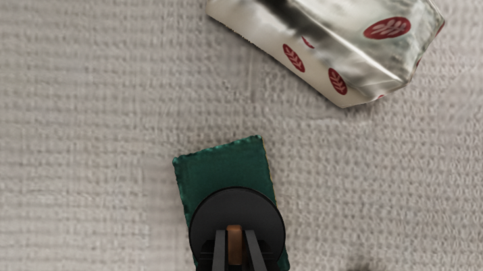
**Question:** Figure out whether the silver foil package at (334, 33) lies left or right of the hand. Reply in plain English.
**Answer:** Going by the photo, right.

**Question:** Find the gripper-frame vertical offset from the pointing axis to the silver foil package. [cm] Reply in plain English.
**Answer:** 12.8 cm up relative to the gripper axis.

